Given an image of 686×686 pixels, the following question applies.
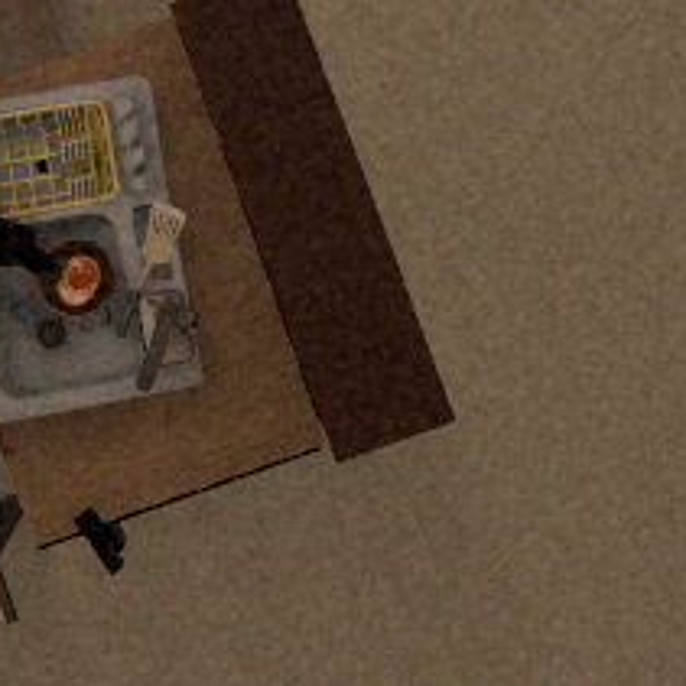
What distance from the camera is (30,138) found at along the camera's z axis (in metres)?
1.353

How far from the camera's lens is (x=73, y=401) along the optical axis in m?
1.337

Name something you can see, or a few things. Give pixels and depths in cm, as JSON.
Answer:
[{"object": "yellow basket", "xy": [89, 105], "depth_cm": 131.9}, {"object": "metal colander", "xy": [60, 251], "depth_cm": 136.1}]

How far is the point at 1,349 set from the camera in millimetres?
1351

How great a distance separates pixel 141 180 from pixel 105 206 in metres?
0.057

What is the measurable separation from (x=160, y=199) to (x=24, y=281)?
0.210 metres

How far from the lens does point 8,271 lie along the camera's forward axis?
1.372m

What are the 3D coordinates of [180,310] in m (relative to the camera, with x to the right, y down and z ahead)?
(-0.191, -0.036, 1.310)

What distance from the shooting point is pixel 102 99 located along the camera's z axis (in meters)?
1.318

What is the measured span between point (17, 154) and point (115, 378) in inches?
12.19

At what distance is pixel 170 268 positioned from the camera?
1370 mm

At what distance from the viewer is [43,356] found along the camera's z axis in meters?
1.387

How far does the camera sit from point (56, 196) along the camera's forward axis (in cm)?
136.1

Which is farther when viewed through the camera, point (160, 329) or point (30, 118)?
point (30, 118)

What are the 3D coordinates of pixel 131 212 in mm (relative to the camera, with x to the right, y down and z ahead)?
(-256, -155, 1334)

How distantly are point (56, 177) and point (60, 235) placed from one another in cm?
7.5

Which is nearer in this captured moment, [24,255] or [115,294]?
[24,255]

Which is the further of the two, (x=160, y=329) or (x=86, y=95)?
(x=86, y=95)
